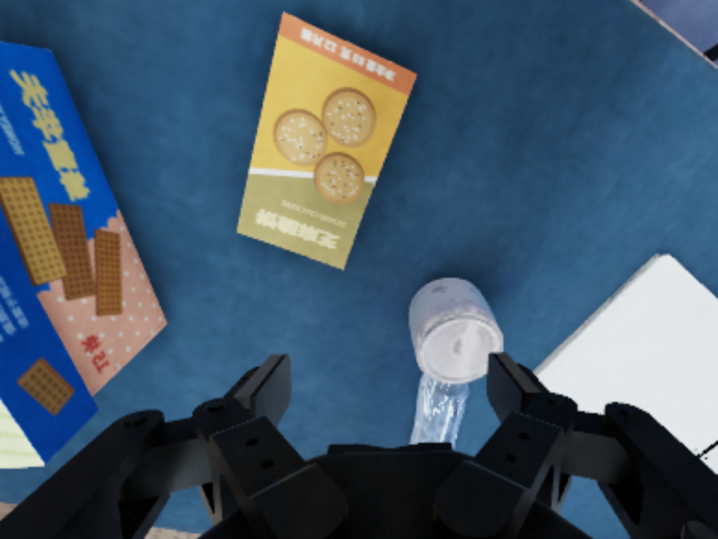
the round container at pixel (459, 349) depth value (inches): 10.2
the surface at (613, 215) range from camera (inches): 10.5
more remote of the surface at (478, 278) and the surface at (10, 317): surface at (478, 278)
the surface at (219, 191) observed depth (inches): 11.1
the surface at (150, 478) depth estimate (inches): 3.8
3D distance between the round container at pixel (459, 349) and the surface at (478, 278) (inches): 3.0
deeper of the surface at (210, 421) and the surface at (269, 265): surface at (269, 265)
